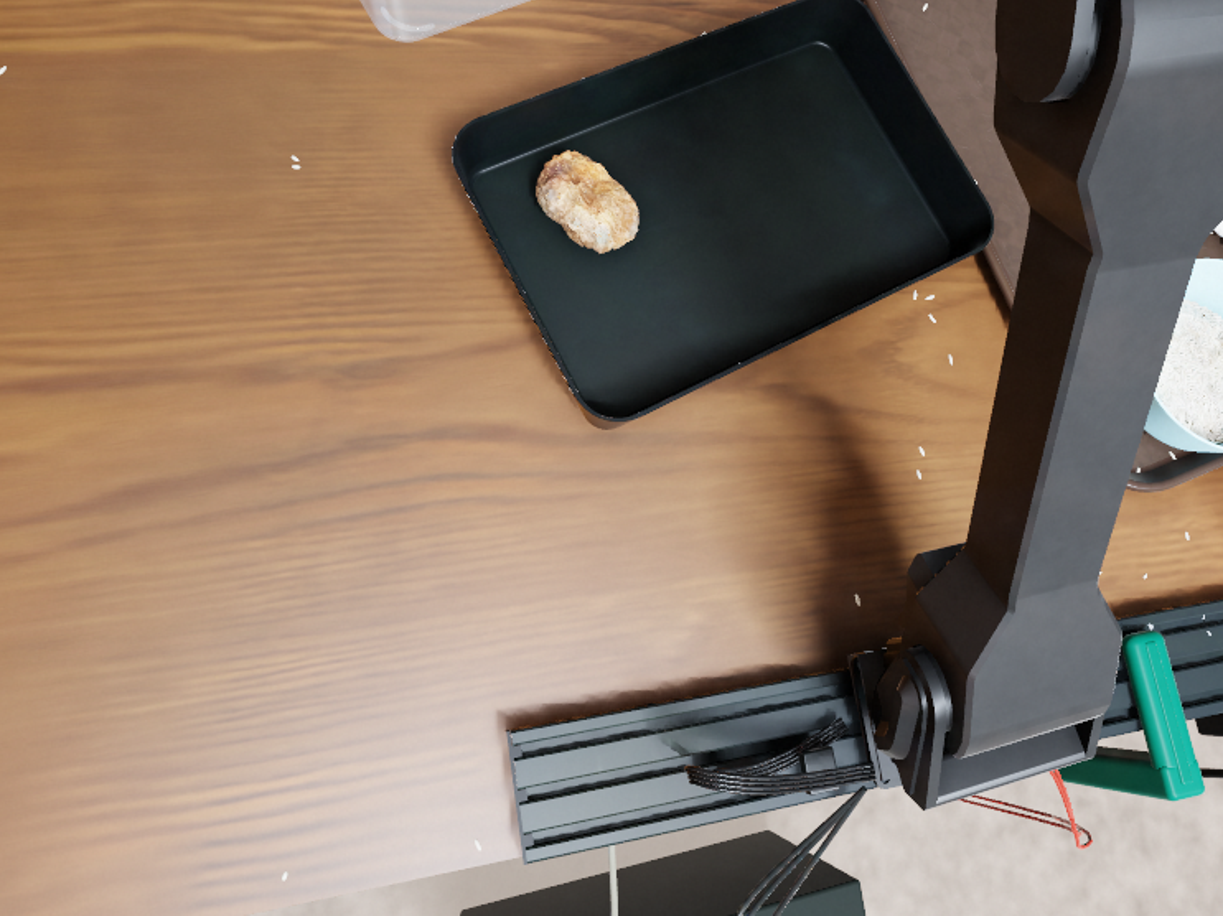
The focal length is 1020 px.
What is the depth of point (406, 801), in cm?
48.7
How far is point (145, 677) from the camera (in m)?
0.48
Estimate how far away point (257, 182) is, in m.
0.55
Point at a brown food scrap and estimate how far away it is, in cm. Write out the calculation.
Location: (584, 219)
Opposite edges: (547, 163), (626, 242)
Apparent size = sqrt((626 - 547)^2 + (242 - 163)^2) = 112 px
Physical size: about 6.1 cm
Distance = focal length * physical size / apparent size = 1020 * 6.1 / 112 = 55.6 cm
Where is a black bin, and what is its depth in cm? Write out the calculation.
Location: (775, 130)
Opposite edges: (516, 288), (919, 91)
Apparent size = sqrt((919 - 516)^2 + (288 - 91)^2) = 449 px
Physical size: about 26.9 cm
Distance = focal length * physical size / apparent size = 1020 * 26.9 / 449 = 61.1 cm
